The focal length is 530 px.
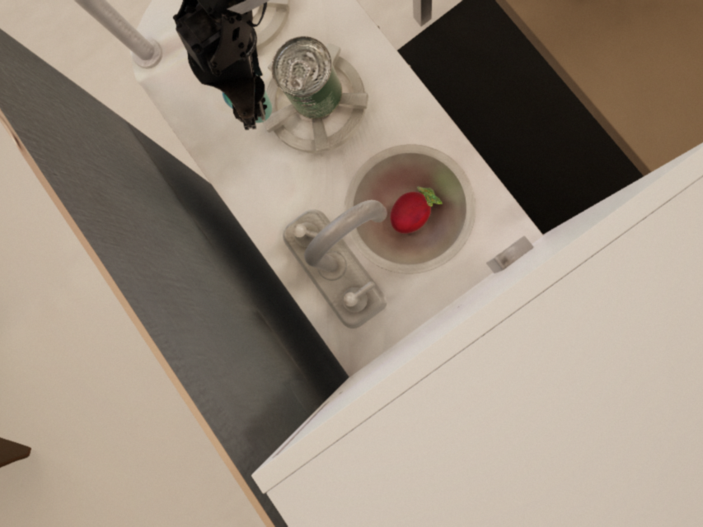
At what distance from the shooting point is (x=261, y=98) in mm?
471

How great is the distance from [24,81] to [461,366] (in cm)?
47.3

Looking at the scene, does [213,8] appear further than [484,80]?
No

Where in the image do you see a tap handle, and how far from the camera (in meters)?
(359, 300), 0.620 meters

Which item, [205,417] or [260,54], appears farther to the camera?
[260,54]

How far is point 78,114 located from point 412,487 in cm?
52.7

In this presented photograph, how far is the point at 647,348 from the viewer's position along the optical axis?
0.268 meters

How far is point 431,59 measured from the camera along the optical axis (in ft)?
3.873

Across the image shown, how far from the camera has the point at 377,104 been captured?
0.679 m

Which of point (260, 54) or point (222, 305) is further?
point (260, 54)

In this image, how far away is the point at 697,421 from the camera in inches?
10.33

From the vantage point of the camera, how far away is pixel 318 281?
0.658 metres

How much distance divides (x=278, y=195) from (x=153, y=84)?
23.4 cm

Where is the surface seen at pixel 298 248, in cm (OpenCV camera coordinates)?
(-6.5, -1.9, 66.5)

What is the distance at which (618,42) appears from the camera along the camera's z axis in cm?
55.3

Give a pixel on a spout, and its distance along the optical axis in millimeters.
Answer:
(359, 212), 511 millimeters

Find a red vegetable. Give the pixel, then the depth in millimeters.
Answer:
(418, 207), 673 millimeters

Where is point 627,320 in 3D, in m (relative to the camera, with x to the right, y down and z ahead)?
(0.141, 0.029, 0.270)

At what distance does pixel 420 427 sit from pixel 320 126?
0.466m

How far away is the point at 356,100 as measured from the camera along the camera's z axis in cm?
65.7
